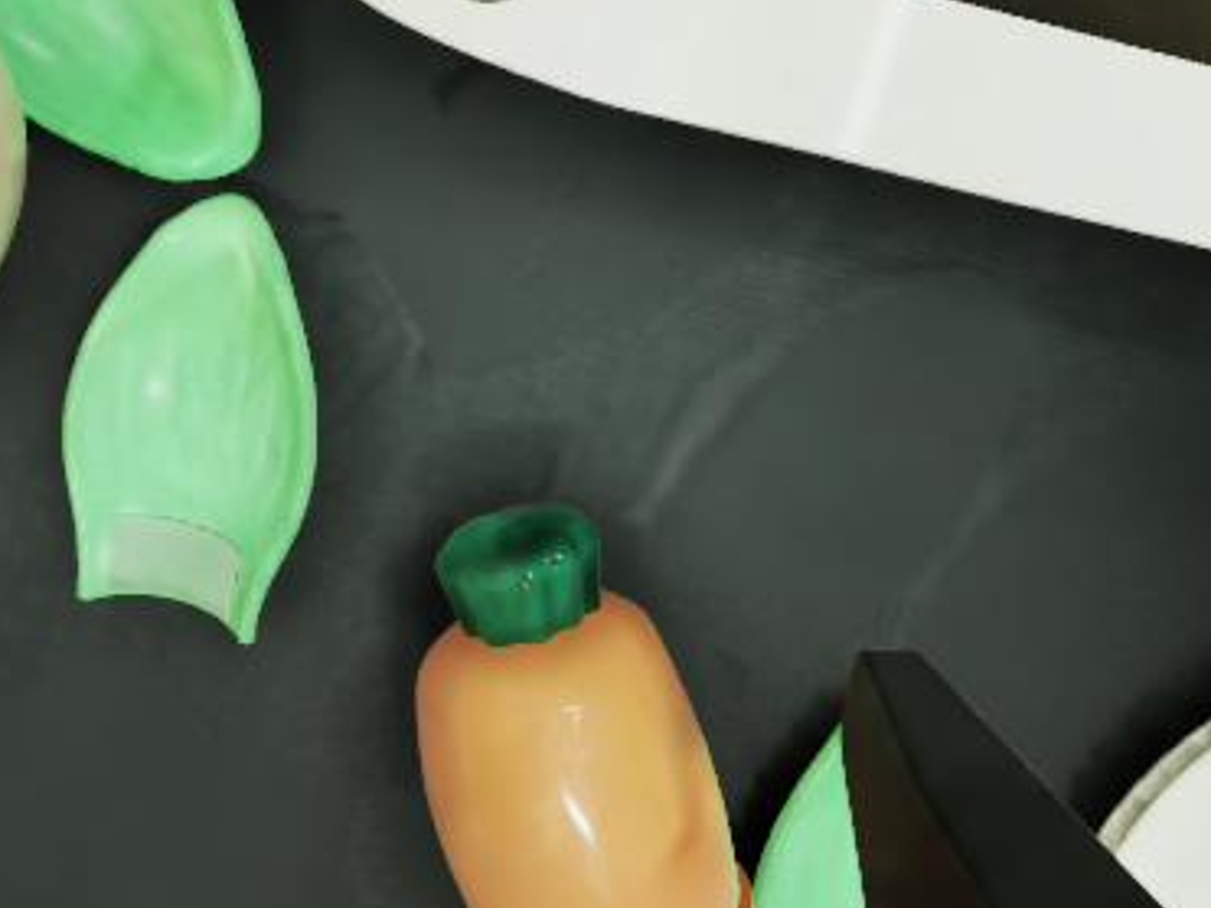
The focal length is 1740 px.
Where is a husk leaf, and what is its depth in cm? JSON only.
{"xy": [161, 377], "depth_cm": 22.8}
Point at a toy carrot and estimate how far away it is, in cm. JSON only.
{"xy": [595, 775], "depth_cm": 20.7}
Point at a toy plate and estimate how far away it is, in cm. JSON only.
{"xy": [1147, 792], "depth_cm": 23.9}
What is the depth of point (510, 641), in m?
0.213
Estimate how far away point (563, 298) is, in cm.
23.0
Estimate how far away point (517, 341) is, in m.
0.231
